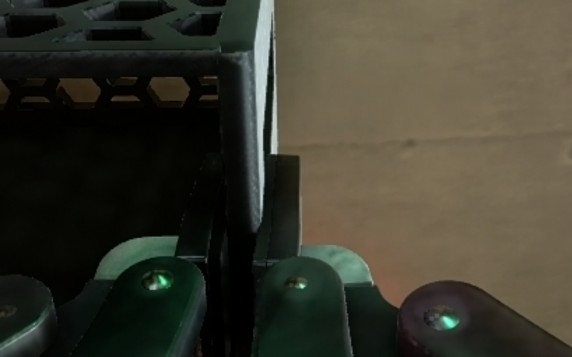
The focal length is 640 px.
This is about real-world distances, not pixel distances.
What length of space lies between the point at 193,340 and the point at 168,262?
13 mm

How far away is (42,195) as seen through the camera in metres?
0.189

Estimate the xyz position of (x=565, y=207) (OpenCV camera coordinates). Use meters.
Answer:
(0.119, 0.012, 0.270)

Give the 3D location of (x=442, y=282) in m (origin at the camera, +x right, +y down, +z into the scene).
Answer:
(0.021, 0.014, 0.085)

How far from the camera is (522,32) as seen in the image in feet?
0.766

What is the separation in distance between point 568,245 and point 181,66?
0.240 meters

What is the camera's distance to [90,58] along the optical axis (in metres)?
0.088

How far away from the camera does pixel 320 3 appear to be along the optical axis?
0.757ft

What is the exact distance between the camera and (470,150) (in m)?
0.258

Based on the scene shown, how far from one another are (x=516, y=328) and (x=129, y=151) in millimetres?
159

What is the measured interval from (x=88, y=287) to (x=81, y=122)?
0.481 feet

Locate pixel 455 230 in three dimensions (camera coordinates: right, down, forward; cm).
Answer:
(7.3, 2.2, 27.7)

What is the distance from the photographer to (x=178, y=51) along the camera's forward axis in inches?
3.43

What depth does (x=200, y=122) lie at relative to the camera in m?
0.230

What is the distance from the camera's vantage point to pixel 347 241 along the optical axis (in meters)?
0.282

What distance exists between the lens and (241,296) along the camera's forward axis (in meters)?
0.107
